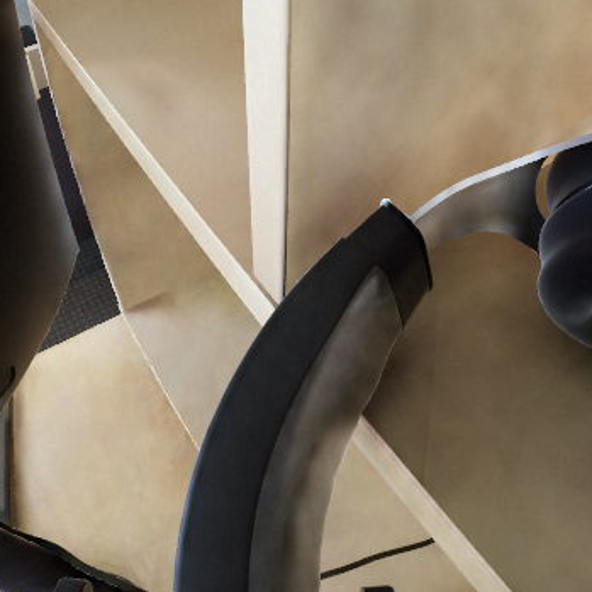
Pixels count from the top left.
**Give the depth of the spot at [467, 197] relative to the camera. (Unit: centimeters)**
Maybe 12.9 cm.

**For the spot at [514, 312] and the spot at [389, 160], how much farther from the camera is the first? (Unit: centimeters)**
Roughly 2.3 cm farther from the camera.

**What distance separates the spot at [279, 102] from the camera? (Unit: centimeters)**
It's about 10.2 cm away.

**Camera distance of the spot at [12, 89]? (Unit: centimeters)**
Approximately 36.6 cm.

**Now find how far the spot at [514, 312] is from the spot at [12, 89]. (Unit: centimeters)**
Somewhere around 41.8 cm.

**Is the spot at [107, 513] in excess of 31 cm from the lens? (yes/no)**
Yes

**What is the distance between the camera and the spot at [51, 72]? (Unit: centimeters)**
42.1 cm from the camera.

